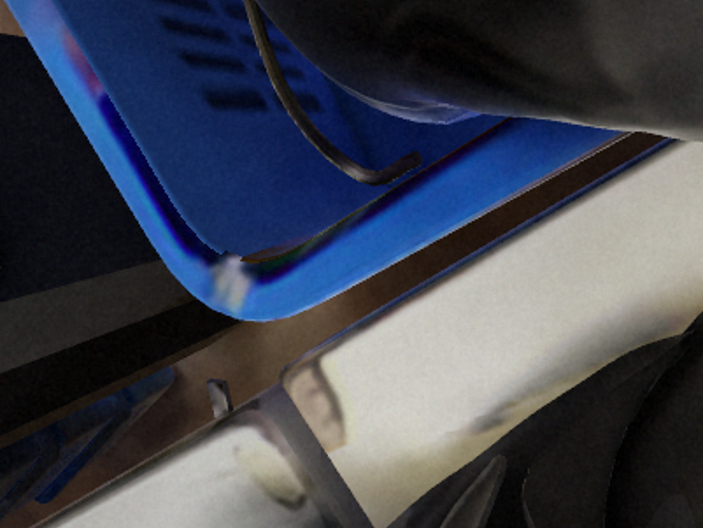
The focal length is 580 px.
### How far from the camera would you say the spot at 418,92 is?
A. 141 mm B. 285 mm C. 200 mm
A

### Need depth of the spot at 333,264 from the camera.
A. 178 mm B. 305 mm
A

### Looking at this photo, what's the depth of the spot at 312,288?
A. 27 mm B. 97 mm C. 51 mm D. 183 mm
D

